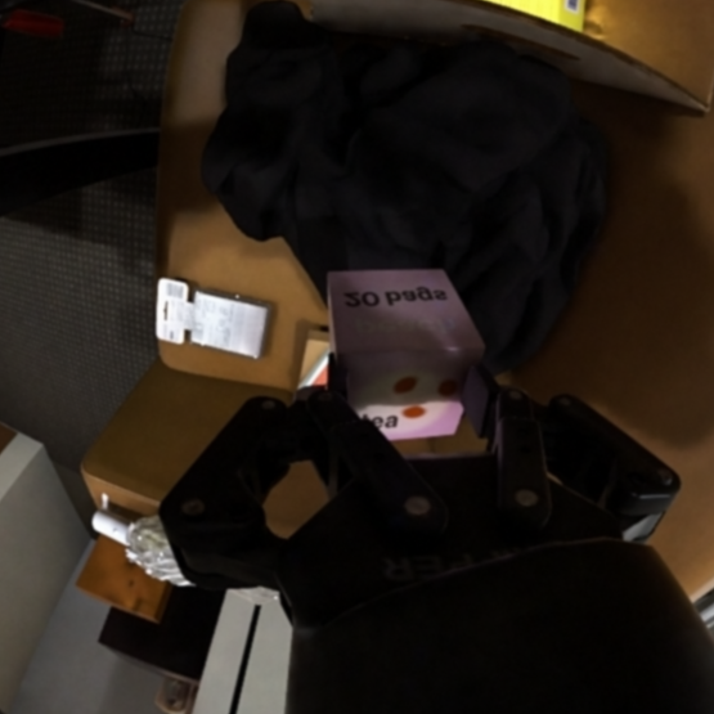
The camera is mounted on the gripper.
the dark cloth at column 402, row 152 depth: 261 mm
proximity winner the blister pack at column 216, row 318 vs the point at column 495, row 658: the point at column 495, row 658
the point at column 658, row 250 distance to camera: 245 mm
